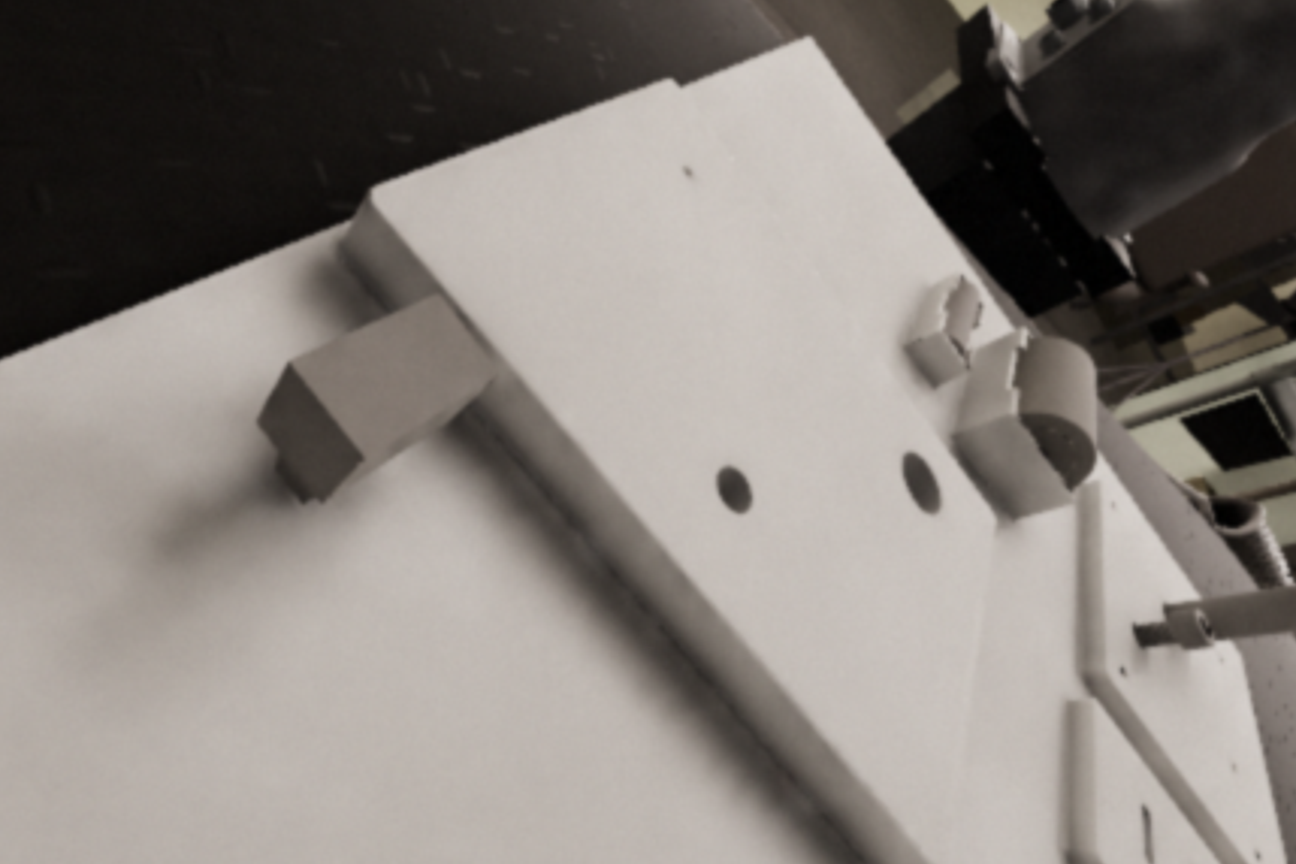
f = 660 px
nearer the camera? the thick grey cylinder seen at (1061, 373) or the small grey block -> The small grey block
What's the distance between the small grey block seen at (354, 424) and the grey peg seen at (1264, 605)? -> 32.7 cm
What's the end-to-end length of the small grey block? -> 2.6 cm
